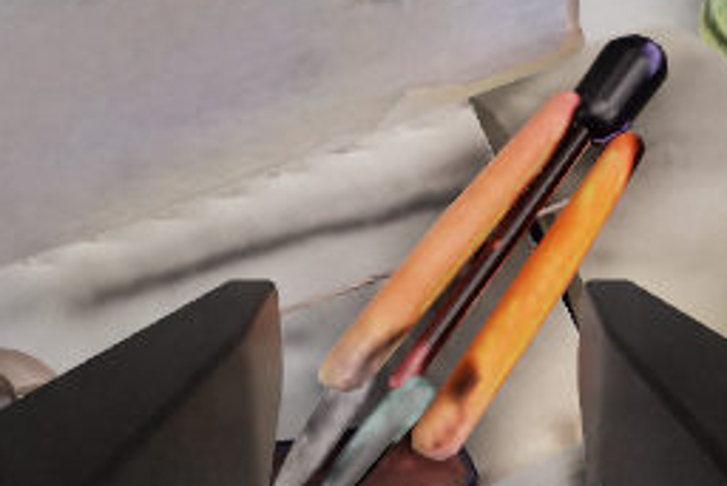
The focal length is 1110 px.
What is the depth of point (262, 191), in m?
0.20
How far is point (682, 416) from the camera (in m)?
0.07
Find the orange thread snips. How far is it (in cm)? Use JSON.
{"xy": [631, 69], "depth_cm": 19.6}
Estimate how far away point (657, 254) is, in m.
0.20
